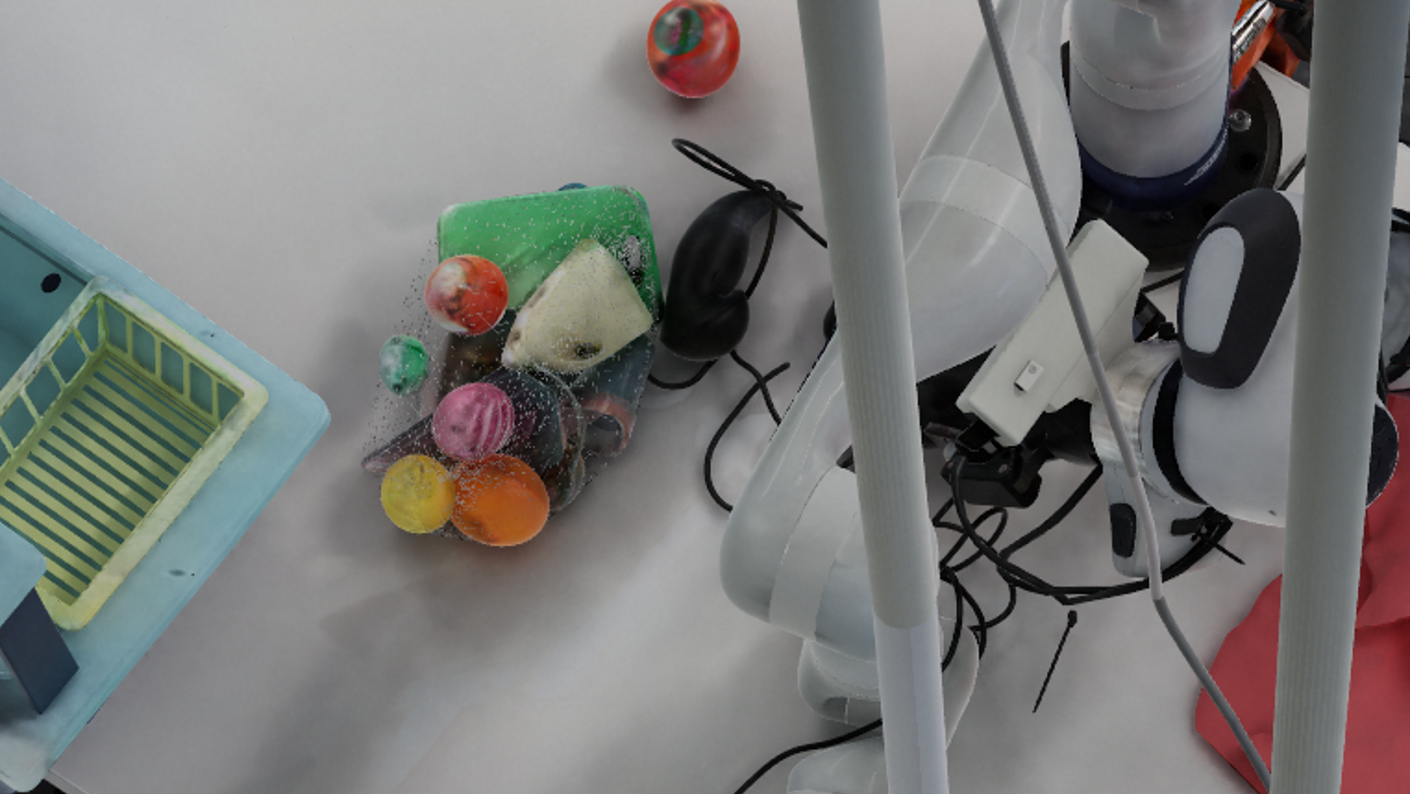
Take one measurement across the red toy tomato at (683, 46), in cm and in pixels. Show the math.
Actual span ≈ 5.6 cm
Opposite edges: (646, 46), (739, 46)
Apparent span = 739 − 646 = 93 px
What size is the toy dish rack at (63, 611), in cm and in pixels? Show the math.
Actual span ≈ 15.5 cm
Opposite edges: (24, 534), (187, 333)
Apparent span = √((187 − 24)² + (534 − 333)²) = 259 px
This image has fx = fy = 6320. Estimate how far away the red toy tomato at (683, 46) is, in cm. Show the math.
Depth = focal length × actual span ÷ apparent span = 6320 × 5.6 ÷ 93 = 380.6 cm
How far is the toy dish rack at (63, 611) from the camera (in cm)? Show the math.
Depth = focal length × actual span ÷ apparent span = 6320 × 15.5 ÷ 259 = 378.2 cm
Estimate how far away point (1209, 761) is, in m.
3.629
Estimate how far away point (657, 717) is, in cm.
366.9
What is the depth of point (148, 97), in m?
3.846
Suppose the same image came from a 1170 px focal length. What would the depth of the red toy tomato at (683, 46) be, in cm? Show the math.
Depth = focal length × actual span ÷ apparent span = 1170 × 5.6 ÷ 93 = 70.5 cm
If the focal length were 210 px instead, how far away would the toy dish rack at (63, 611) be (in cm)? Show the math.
Depth = focal length × actual span ÷ apparent span = 210 × 15.5 ÷ 259 = 12.6 cm
